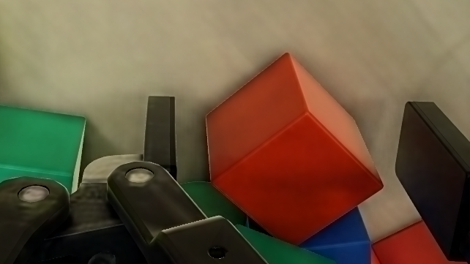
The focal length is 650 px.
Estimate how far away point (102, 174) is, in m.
0.129
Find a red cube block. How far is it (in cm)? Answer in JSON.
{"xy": [305, 148], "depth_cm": 14.7}
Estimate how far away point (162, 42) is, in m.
0.167
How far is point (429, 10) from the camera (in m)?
0.164
